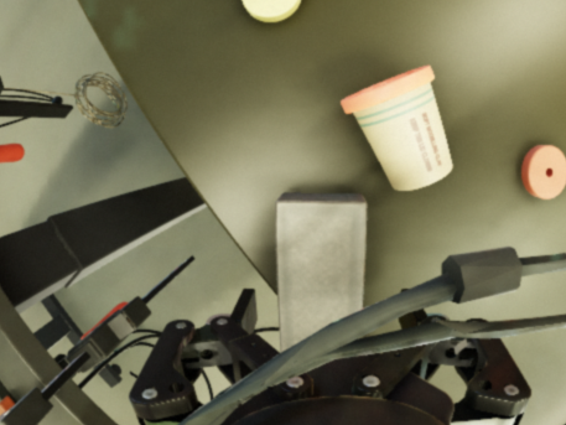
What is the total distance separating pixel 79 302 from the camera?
1152mm

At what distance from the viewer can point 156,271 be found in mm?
1064

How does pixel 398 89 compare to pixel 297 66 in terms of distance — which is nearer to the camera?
pixel 398 89

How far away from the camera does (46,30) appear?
951mm

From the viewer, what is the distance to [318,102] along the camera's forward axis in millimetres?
196

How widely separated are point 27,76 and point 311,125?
4.582ft

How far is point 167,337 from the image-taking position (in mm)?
135

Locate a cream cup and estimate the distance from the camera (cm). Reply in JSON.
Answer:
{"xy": [411, 117], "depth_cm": 14.8}

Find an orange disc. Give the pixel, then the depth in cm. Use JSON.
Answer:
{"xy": [548, 180], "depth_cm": 17.3}

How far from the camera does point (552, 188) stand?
17.3 centimetres

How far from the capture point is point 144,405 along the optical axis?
0.309 feet

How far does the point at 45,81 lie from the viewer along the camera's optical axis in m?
0.990

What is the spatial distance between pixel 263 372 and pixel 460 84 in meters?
0.200

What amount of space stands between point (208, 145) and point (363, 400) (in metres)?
0.179

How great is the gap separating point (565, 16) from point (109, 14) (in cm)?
34.2

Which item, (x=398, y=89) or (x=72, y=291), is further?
(x=72, y=291)

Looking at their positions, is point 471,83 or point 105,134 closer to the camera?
point 471,83

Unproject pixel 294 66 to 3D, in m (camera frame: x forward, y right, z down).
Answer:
(0.193, 0.005, -0.089)

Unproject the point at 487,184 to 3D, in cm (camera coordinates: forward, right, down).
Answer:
(19.1, 13.3, -1.8)
